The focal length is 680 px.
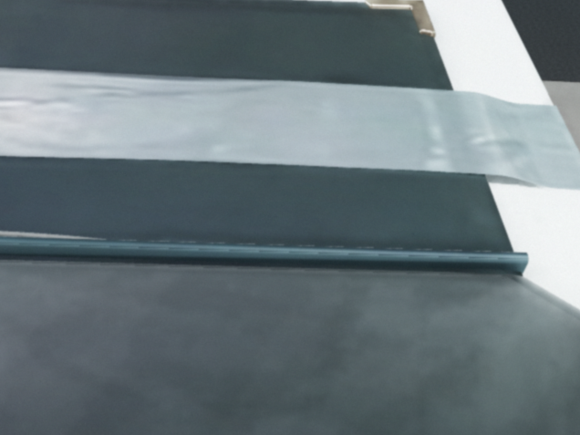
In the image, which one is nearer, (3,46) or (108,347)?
(108,347)

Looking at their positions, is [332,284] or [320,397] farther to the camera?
[332,284]

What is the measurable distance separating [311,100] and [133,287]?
118 millimetres

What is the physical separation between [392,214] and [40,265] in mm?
108

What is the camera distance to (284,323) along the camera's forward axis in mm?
145

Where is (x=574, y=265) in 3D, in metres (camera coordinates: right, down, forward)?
(0.089, 0.015, 0.215)

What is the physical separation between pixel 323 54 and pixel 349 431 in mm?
213

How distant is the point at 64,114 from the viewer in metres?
0.244

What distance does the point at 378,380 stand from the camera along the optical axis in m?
0.113

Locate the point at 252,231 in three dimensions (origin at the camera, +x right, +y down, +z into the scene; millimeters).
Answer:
(-12, 4, 211)

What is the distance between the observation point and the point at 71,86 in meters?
0.256

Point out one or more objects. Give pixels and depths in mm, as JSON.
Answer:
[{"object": "black rectangular cover", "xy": [243, 219], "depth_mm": 214}]

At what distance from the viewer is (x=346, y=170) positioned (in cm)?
23.3

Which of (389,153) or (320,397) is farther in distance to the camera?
(389,153)

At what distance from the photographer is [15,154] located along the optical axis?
228mm

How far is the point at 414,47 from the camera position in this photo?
29.1 cm

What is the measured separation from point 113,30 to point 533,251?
0.188 m

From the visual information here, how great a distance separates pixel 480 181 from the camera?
0.234m
